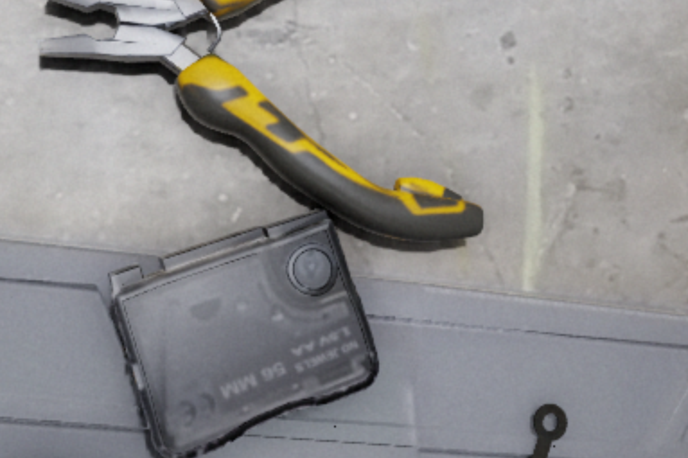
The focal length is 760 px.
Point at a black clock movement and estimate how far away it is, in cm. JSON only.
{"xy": [227, 372], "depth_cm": 18.3}
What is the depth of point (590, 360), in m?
0.218
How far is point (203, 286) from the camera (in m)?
0.186
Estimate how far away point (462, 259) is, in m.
0.216
